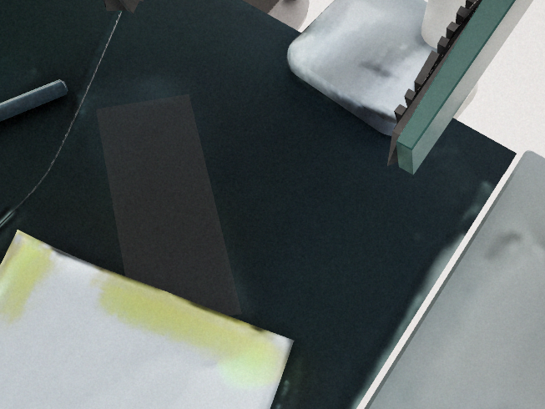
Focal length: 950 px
Tell me the distance between the camera and the point at (55, 302).
466mm
Let me know the depth of the point at (233, 56).
550mm
I want to know how far the point at (27, 295) is from the camera.
466mm
Would you say the point at (308, 166) or the point at (207, 401) is farther from the camera?
The point at (308, 166)
How far off is the point at (233, 56) from the point at (27, 295)?
183mm
Give the depth of the point at (259, 123) relative to the camera.
530mm
the point at (237, 248) further than 900mm from cam
Answer yes or no.
No
